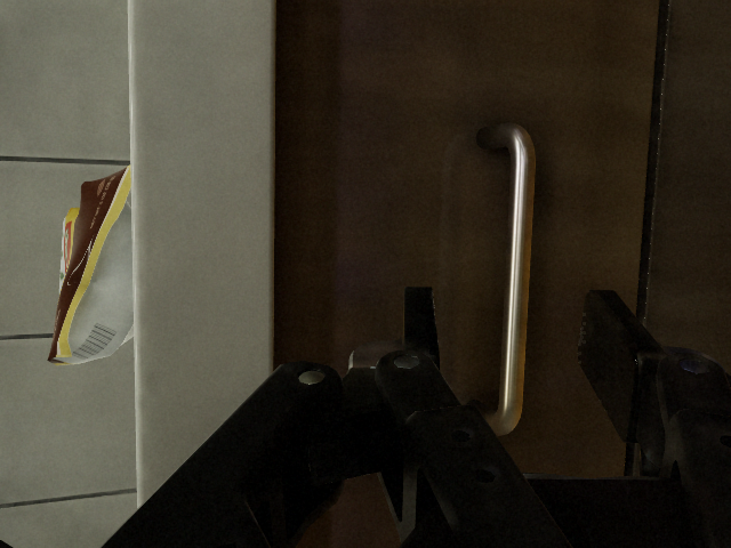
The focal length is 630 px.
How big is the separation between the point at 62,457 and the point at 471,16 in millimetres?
738

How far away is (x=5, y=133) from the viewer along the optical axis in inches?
27.50

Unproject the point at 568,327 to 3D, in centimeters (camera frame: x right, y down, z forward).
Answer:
(8.0, 2.1, 25.1)

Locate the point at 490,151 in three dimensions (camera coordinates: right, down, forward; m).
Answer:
(0.046, -0.045, 0.231)

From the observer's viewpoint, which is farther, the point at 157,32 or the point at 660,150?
the point at 660,150

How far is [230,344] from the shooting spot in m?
0.18

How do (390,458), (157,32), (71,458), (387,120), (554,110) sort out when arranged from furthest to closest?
(71,458) → (554,110) → (387,120) → (157,32) → (390,458)

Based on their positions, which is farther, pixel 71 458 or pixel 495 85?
pixel 71 458

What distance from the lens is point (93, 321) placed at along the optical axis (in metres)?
0.35

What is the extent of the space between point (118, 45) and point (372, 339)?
0.64 m

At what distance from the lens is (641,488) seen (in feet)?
0.31

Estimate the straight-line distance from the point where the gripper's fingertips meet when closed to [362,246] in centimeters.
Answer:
6.6

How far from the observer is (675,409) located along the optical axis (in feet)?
0.36

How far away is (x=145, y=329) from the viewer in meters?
0.17

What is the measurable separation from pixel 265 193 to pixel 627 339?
10.0 centimetres

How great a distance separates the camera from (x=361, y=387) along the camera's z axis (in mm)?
125

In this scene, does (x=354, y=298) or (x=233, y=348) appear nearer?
(x=233, y=348)

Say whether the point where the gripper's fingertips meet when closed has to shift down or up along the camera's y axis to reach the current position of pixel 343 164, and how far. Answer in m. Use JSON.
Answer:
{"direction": "up", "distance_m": 0.049}

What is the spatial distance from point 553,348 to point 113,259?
0.24 m

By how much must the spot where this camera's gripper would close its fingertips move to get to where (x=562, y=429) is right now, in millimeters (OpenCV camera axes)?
(43, 51, 86)

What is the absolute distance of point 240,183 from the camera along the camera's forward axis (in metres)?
0.17

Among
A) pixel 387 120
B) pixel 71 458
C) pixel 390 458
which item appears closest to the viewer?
pixel 390 458

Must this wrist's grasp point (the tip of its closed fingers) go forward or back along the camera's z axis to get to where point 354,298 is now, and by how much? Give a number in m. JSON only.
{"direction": "forward", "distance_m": 0.050}

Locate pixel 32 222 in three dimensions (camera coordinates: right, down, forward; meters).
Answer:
(-0.378, -0.059, 0.717)

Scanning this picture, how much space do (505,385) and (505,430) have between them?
17 mm

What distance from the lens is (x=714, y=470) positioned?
0.289 ft

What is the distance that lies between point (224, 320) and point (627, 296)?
16.8cm
